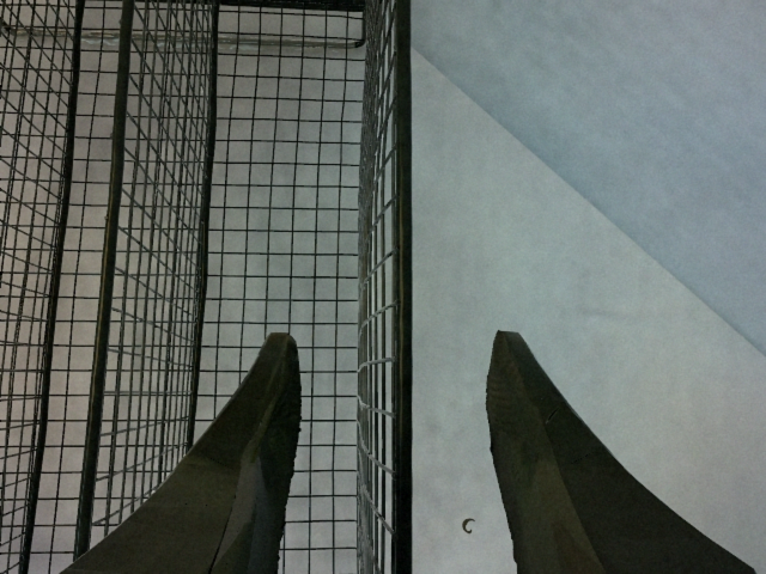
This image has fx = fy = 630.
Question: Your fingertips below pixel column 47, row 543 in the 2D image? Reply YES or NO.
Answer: NO

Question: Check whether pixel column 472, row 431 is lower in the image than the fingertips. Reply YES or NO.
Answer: YES

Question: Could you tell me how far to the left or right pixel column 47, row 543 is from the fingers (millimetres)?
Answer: Left by 189 millimetres

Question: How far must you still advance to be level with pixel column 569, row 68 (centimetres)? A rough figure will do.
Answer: 22 centimetres

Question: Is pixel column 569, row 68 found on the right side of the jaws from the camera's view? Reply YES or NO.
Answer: YES

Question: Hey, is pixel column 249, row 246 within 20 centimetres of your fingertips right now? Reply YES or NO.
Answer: NO

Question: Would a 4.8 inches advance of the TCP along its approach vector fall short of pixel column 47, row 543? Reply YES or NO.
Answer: NO

